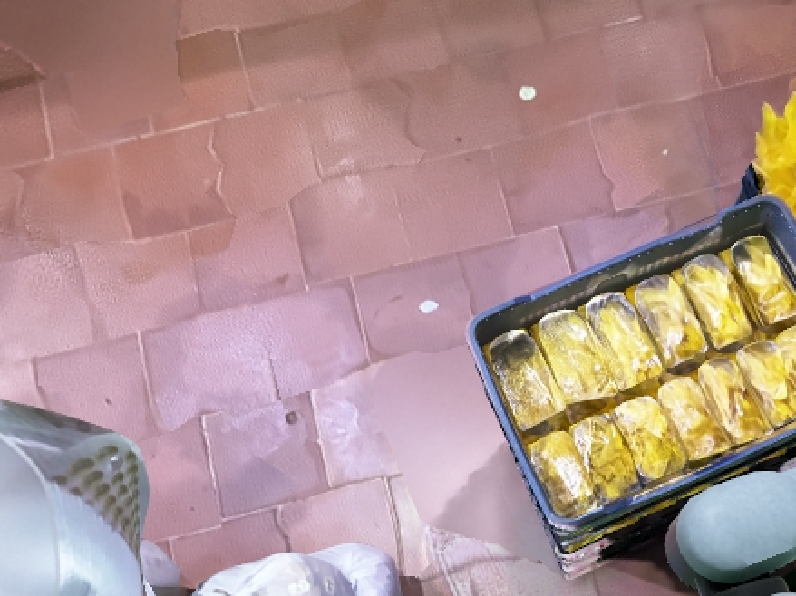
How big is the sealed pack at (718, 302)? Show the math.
Actual size ≈ 17.0 cm
Opposite edges: (696, 257), (737, 340)
Size in pixels = √((737 - 696)² + (340 - 257)²) = 93 px
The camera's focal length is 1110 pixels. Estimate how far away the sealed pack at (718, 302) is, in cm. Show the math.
Depth = focal length × actual size / size in pixels = 1110 × 17.0 / 93 = 202.9 cm
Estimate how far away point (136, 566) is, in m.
1.913
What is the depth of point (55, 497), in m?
1.836
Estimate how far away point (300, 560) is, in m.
2.130
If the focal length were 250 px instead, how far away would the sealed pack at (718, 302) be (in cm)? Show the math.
Depth = focal length × actual size / size in pixels = 250 × 17.0 / 93 = 45.7 cm
